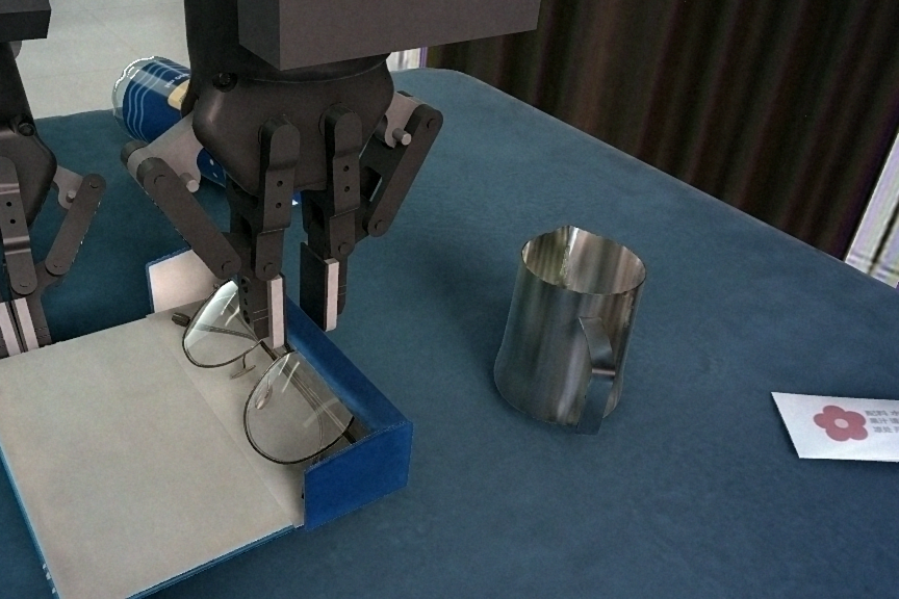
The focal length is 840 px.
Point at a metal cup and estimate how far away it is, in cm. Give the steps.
Position in the image: (596, 277)
Opposite edges: (547, 422), (592, 234)
Span in the image = √((592 - 547)² + (422 - 234)²) = 193 px
Real span ≈ 9.9 cm
Depth = focal length × real span / span in the image = 840 × 9.9 / 193 = 43.1 cm
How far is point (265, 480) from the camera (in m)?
0.340
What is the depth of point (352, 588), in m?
0.335
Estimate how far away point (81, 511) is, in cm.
32.3
